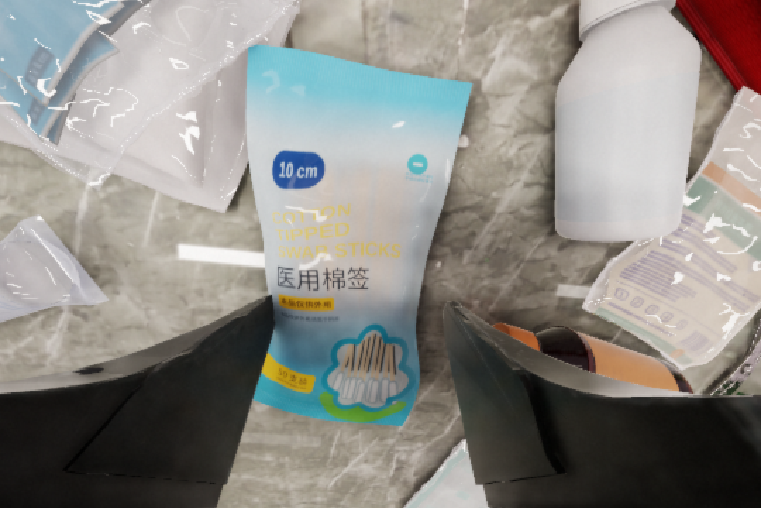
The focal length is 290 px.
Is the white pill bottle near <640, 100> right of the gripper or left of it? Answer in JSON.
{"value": "right"}
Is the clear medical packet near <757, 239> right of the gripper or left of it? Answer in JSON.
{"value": "right"}
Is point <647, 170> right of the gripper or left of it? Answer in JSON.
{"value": "right"}
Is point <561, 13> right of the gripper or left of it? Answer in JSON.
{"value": "right"}
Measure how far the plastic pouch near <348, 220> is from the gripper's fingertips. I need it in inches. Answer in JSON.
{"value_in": 1.3}
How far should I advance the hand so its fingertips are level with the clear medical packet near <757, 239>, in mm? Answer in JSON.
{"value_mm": 20}
